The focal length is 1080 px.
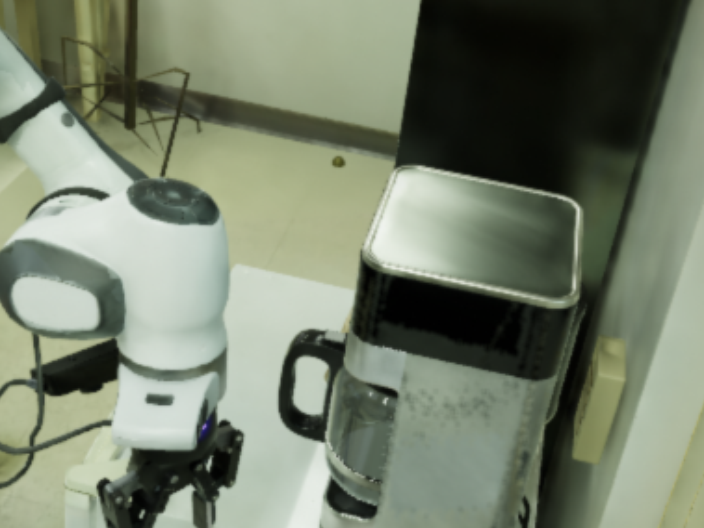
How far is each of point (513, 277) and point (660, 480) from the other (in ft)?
0.961

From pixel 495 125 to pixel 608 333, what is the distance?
306 millimetres

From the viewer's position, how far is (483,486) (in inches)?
42.01

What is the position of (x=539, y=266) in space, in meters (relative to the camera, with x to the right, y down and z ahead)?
(0.171, 0.002, 0.985)

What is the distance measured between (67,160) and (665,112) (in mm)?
721

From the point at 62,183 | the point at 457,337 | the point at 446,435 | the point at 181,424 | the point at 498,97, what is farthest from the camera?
the point at 498,97

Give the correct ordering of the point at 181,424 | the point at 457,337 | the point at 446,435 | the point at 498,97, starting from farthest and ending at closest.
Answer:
the point at 498,97
the point at 446,435
the point at 457,337
the point at 181,424

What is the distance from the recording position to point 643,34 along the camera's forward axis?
4.230 feet

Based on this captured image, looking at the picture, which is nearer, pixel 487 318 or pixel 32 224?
pixel 32 224

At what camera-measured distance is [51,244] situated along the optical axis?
2.678 ft

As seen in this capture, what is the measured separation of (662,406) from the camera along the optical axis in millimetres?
1049

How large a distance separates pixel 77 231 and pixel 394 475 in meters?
0.432

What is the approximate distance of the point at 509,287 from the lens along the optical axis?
0.951 m

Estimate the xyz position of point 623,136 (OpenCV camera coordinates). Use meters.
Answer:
(0.345, -0.162, 1.363)

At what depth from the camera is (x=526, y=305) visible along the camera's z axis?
3.101ft

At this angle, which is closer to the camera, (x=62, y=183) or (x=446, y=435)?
(x=62, y=183)

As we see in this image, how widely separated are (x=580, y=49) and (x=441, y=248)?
1.491ft

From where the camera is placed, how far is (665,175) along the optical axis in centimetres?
117.3

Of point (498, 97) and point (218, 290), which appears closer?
point (218, 290)

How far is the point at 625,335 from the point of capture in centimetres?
123.7

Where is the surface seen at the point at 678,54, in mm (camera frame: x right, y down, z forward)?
(388, -248, 1266)

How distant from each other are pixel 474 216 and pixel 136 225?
37.3cm

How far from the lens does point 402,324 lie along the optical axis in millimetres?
983
